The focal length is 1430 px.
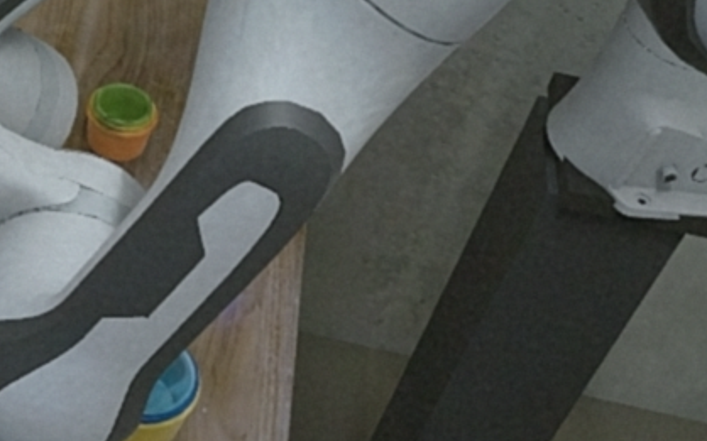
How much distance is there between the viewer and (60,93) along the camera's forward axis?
94.6cm

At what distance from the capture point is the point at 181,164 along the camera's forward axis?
630 mm

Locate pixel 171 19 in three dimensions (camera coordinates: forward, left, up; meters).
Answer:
(1.367, 0.174, 0.192)

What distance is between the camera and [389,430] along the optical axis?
1751mm

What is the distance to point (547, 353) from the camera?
1500 mm

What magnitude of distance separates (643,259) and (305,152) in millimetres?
837

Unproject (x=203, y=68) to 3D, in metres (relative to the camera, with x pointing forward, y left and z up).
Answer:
(0.634, 0.066, 0.067)

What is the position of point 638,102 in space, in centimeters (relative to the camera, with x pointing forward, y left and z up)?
(128.7, -24.8, 10.3)

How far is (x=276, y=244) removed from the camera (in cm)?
64.6

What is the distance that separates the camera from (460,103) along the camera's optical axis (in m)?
1.982

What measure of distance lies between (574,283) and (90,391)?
2.691ft

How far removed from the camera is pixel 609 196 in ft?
4.351

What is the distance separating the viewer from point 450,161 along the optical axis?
2.052 m

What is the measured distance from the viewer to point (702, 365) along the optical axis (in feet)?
7.599
